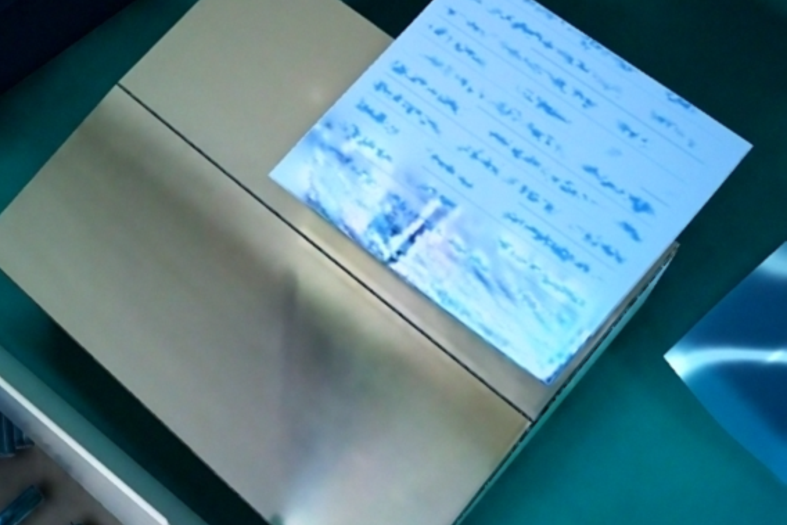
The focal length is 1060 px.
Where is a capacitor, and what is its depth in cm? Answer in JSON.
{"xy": [6, 521], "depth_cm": 70.9}
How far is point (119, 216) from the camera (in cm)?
65.1
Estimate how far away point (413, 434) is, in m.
0.59
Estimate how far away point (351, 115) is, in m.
0.65
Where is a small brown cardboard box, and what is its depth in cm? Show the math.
Pixel: (316, 337)
Edge pixels: (114, 86), (533, 435)
Size in pixels = √((533 − 114)² + (435 − 86)²) = 545 px
Actual size ≈ 33.5 cm
Distance = focal length × actual size ÷ size in pixels = 1060 × 33.5 ÷ 545 = 65.2 cm
